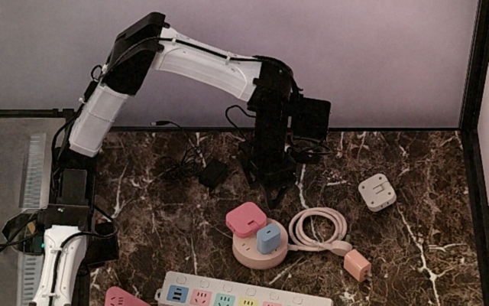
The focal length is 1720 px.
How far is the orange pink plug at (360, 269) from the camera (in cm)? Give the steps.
Physical size ≈ 6.5 cm
Opposite edges: (346, 254), (371, 280)
Size in the image = √((371 − 346)² + (280 − 254)²) = 36 px
Distance from the camera = focal length × physical size ÷ size in the image = 1720 × 6.5 ÷ 36 = 310.6 cm
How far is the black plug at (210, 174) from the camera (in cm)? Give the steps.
Physical size ≈ 5.6 cm
Opposite edges: (202, 185), (221, 162)
Size in the image = √((221 − 202)² + (185 − 162)²) = 30 px
Distance from the camera = focal length × physical size ÷ size in the image = 1720 × 5.6 ÷ 30 = 321.1 cm
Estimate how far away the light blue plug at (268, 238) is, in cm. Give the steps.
Physical size ≈ 5.3 cm
Opposite edges: (268, 224), (268, 253)
Size in the image = 253 − 224 = 29 px
Distance from the camera = focal length × physical size ÷ size in the image = 1720 × 5.3 ÷ 29 = 314.3 cm
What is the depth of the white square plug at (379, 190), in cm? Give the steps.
Physical size ≈ 5.8 cm
Opposite edges: (363, 199), (390, 185)
Size in the image = √((390 − 363)² + (199 − 185)²) = 30 px
Distance from the camera = focal length × physical size ÷ size in the image = 1720 × 5.8 ÷ 30 = 332.5 cm
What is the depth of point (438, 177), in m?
3.264
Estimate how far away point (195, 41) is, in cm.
288.6
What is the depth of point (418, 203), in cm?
322.1
